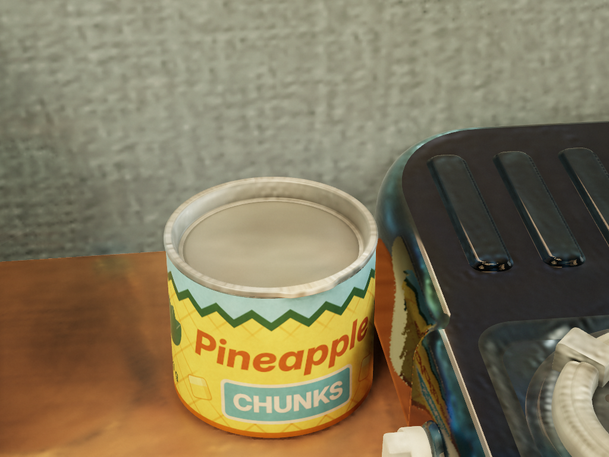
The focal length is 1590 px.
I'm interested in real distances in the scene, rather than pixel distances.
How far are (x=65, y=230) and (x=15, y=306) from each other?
0.139ft

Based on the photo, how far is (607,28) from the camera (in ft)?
1.88

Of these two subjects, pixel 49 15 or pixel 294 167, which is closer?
pixel 49 15

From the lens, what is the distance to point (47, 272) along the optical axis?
0.58 meters

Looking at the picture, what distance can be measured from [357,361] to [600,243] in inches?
3.35

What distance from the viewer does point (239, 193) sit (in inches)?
20.66

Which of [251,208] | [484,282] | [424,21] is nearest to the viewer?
[484,282]

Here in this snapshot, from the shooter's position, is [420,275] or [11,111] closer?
[420,275]

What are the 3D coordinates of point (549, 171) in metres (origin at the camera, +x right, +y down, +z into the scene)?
(0.083, -0.019, 0.538)

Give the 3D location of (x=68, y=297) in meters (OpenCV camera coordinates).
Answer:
(-0.084, 0.025, 0.569)

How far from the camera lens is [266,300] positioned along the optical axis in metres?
0.47

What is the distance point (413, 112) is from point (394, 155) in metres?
0.02

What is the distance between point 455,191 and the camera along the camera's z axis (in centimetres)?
52.2

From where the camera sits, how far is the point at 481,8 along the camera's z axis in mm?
563

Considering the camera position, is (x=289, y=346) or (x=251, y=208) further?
(x=251, y=208)

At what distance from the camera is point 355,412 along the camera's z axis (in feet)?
1.69

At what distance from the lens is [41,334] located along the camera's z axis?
55.0 centimetres

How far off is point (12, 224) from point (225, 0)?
11.8 cm

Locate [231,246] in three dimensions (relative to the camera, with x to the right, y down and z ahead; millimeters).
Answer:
(-23, 6, 503)

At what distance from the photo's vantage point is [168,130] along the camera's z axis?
1.888ft

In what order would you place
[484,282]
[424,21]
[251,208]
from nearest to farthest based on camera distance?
[484,282] → [251,208] → [424,21]

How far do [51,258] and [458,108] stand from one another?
0.16m

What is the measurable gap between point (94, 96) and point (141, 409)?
0.388 feet
